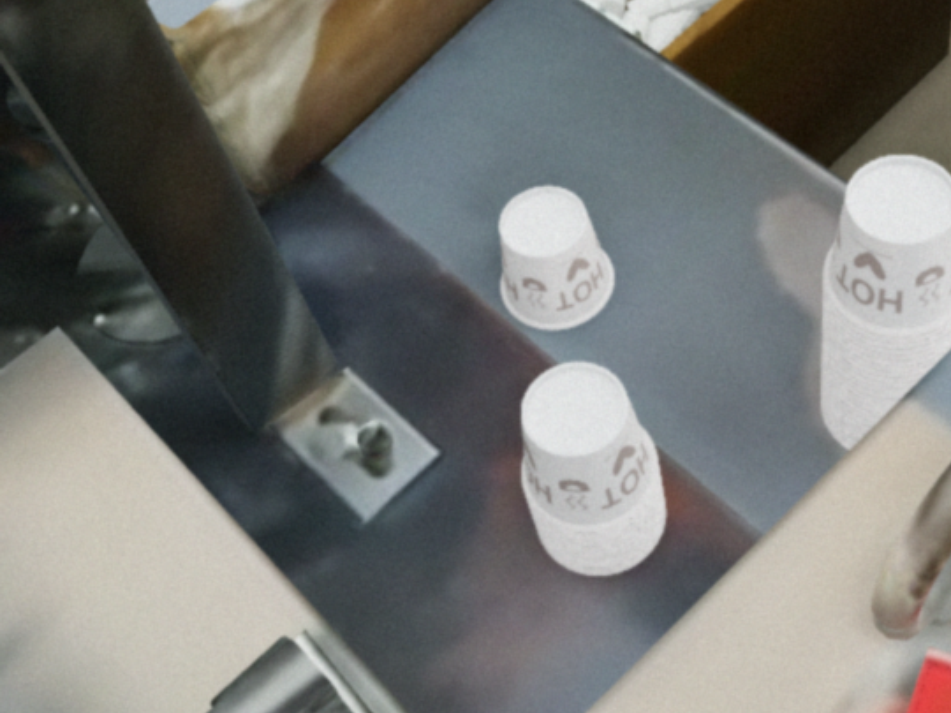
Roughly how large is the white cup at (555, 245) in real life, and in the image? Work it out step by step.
True size ≈ 5.8 cm
Opposite edges: (554, 186), (558, 329)
Apparent size = √((558 - 554)² + (329 - 186)²) = 143 px
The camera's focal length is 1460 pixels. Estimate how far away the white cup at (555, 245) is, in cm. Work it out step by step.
Distance = focal length · true size / apparent size = 1460 · 5.8 / 143 = 59.2 cm
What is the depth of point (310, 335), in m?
0.564
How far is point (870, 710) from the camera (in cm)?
30.7
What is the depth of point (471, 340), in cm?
59.0
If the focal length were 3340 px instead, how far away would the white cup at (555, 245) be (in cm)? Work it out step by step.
Distance = focal length · true size / apparent size = 3340 · 5.8 / 143 = 135.5 cm
